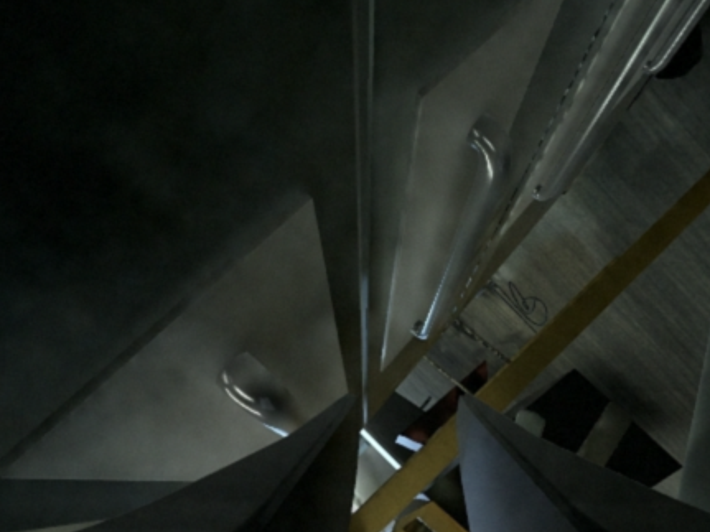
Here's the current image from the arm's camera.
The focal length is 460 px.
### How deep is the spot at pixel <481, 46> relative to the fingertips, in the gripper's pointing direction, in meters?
0.037

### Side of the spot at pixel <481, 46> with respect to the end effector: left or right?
right

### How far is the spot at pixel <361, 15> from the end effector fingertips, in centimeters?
7.8

